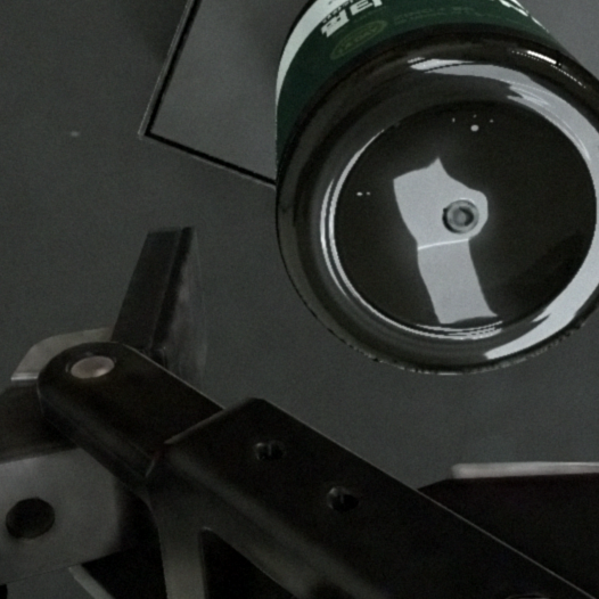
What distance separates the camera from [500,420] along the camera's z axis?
0.427 metres

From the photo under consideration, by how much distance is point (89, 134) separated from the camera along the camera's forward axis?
36.3cm

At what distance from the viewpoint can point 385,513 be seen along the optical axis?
80 millimetres

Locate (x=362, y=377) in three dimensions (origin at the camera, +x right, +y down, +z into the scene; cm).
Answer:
(2.6, 3.1, 41.5)

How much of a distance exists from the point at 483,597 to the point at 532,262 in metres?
0.111

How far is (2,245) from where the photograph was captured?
383mm

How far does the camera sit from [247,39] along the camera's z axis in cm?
27.0

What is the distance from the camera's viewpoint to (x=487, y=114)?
162mm

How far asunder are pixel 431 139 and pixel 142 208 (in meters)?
0.228

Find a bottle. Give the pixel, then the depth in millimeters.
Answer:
(462, 212), 173 millimeters

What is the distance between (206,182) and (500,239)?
212mm

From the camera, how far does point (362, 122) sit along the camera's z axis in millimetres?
161

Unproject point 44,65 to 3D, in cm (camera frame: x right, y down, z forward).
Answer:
(-9.1, -8.3, 35.0)

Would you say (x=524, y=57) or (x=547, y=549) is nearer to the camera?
(x=547, y=549)

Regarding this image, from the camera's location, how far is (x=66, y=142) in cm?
36.4

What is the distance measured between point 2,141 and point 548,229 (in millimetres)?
248
